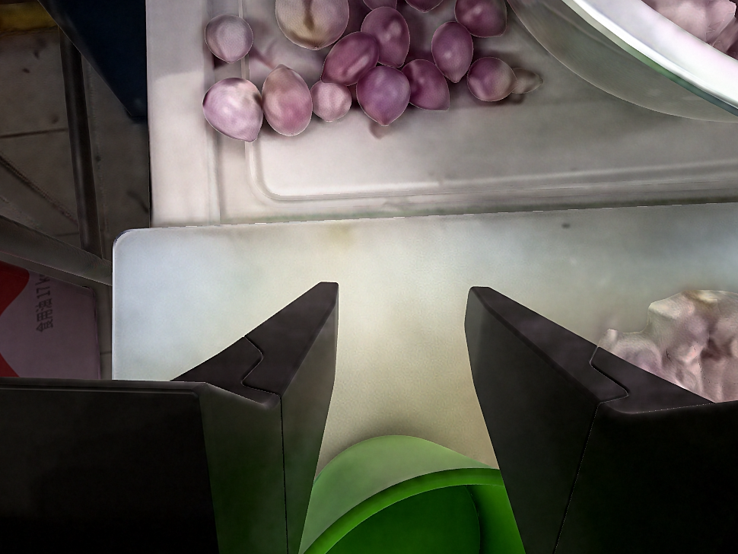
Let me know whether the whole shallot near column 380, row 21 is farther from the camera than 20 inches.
no
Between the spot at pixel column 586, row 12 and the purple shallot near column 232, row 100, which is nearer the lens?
the spot at pixel column 586, row 12
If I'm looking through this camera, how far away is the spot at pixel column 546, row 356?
74 millimeters
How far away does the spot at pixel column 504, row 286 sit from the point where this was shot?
237 millimeters
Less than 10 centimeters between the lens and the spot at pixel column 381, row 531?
no
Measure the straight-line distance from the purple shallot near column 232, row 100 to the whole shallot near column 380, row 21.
79 millimeters
